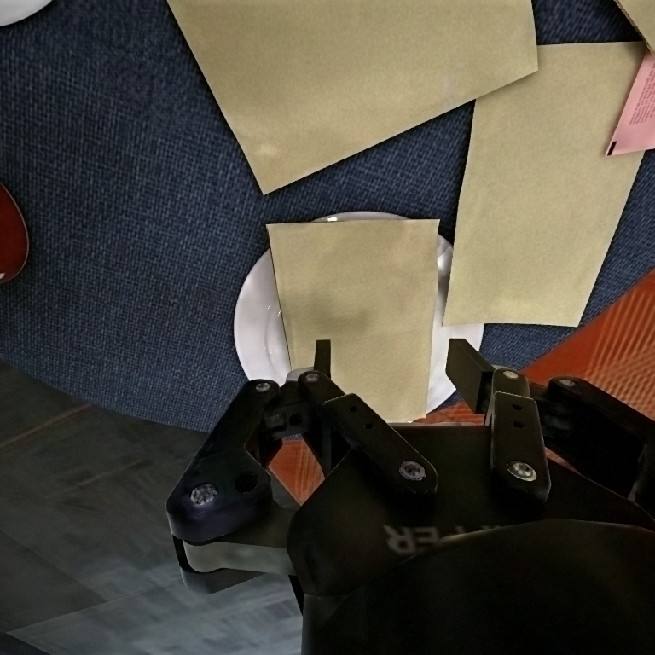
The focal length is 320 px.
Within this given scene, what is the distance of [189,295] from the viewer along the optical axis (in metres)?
0.232

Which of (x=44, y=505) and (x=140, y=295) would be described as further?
(x=44, y=505)

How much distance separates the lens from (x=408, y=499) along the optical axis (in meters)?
0.071

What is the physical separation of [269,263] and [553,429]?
178mm

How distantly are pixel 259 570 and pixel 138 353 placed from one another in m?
0.227

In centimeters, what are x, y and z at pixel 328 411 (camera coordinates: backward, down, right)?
(-10.0, 2.6, 0.0)

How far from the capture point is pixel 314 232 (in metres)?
0.191

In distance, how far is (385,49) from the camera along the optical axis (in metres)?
0.168

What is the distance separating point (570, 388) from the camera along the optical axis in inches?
4.50

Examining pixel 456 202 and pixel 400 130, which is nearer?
pixel 400 130

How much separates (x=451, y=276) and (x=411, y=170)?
0.235ft

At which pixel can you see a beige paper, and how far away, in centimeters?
[546,263], 21.8 centimeters

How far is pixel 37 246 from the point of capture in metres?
0.216

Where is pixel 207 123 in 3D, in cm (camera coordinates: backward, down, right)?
(-18.5, -11.9, -7.0)

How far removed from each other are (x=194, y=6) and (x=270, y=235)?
4.62 inches

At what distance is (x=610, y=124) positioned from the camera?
0.183 m

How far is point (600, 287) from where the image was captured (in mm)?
229
